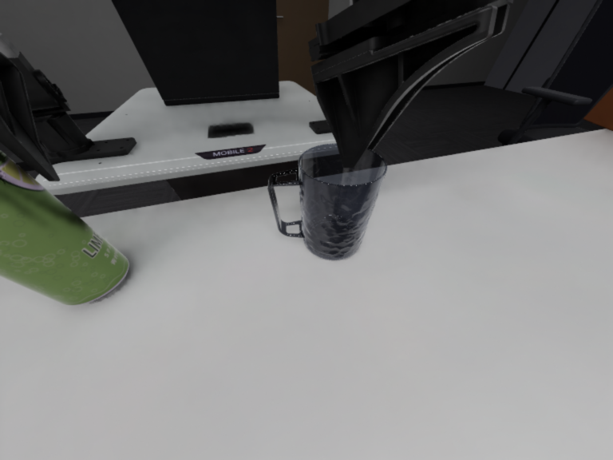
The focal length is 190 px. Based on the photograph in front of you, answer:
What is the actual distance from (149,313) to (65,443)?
3.19 inches

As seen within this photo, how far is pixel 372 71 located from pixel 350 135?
0.152ft

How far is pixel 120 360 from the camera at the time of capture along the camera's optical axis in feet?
0.500

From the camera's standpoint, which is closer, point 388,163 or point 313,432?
point 313,432

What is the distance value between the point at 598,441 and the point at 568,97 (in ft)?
4.558

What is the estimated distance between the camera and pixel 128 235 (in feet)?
0.803

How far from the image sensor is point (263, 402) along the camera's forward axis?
13.5cm

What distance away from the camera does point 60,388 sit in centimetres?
14.1

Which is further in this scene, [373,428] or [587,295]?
[587,295]

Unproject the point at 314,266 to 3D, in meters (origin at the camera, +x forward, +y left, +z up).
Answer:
(0.212, -0.008, -0.040)

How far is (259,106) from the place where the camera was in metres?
0.638

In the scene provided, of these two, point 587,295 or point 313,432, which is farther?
point 587,295

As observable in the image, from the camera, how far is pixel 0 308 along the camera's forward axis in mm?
181

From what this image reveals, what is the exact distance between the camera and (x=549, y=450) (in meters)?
0.119

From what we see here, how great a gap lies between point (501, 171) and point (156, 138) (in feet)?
2.359

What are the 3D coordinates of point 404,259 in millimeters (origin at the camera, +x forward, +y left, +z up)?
(217, -110, -34)

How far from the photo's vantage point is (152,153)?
15.53 inches

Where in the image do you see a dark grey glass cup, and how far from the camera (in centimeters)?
(335, 206), 15.6 centimeters
